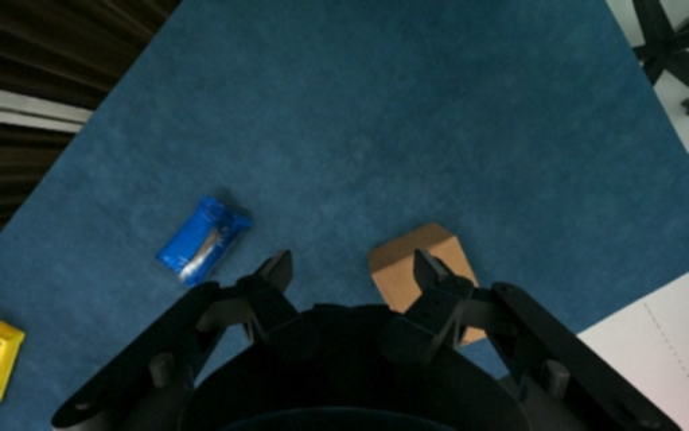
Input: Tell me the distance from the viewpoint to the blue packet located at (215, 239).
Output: ~9.3 in
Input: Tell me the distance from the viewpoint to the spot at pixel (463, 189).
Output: ~9.5 in
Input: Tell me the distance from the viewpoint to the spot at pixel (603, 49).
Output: ~8.1 in
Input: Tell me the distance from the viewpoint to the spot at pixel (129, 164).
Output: ~10.1 in
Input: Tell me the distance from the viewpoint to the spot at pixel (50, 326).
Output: ~12.3 in
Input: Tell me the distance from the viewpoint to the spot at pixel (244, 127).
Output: ~9.4 in
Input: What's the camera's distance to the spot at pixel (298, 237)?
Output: ~10.4 in
